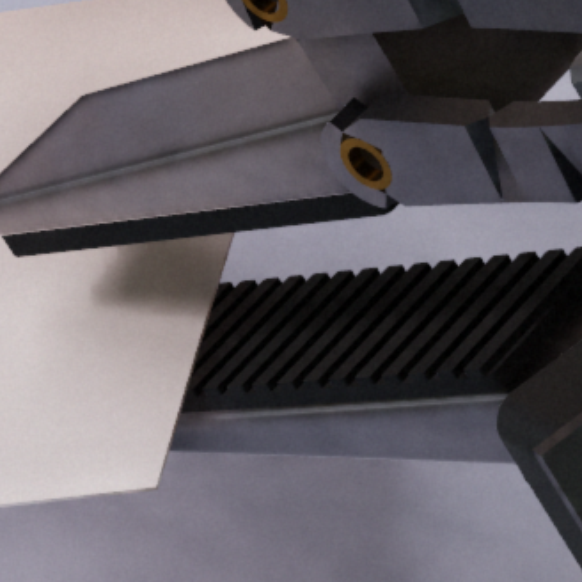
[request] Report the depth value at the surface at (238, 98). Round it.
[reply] It's 17 in away.
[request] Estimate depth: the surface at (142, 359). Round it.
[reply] It's roughly 18 in from the lens.
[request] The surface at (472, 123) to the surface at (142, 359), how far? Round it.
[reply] Approximately 3 in.
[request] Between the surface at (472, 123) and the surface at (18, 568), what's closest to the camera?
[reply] The surface at (472, 123), by the look of it.
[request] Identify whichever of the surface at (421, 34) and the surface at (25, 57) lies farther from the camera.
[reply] The surface at (25, 57).
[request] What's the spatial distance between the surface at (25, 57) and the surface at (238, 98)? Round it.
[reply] Around 3 in.
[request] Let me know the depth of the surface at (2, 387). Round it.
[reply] 18 in, roughly.
